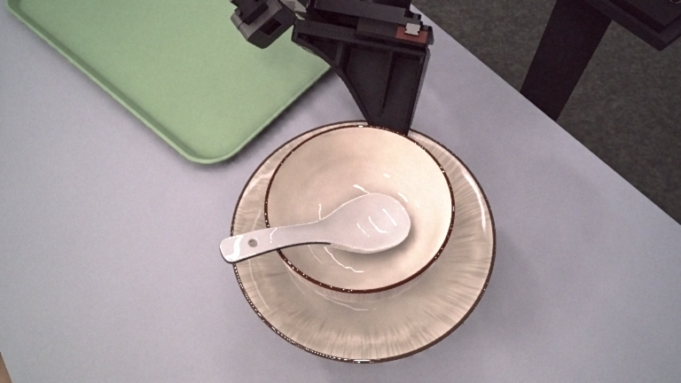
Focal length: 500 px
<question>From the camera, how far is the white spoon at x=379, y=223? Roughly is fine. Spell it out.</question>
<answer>Thirty-five centimetres</answer>
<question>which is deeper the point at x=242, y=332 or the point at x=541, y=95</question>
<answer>The point at x=541, y=95</answer>
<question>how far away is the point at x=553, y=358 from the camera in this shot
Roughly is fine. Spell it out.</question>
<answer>Thirty-six centimetres</answer>
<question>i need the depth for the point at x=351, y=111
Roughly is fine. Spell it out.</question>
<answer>Forty-eight centimetres</answer>
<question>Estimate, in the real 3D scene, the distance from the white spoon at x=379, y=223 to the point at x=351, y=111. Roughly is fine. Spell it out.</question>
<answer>Seventeen centimetres</answer>
